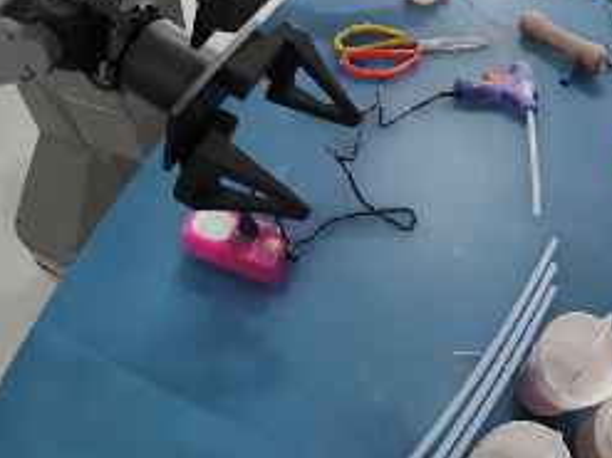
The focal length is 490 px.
The z-distance from the camera to the twine spool located at column 588, row 58 is 569 millimetres.
The estimated distance from the twine spool located at column 588, row 58 to the small bucket located at column 553, row 377 is 448 millimetres.
Comparing point column 496, row 402 with point column 107, row 97, the nearer to the camera is point column 496, row 402.
Comparing the small bucket located at column 553, row 377 and point column 367, row 253, the smaller distance from the camera belongs to the small bucket located at column 553, row 377.
Relative to the camera, point column 509, row 40 sits at a depth of 651 millimetres.
Along the camera's viewing axis, point column 263, row 352 is 413 millimetres out.
The distance between the lens and point column 588, row 97 is 581 millimetres.
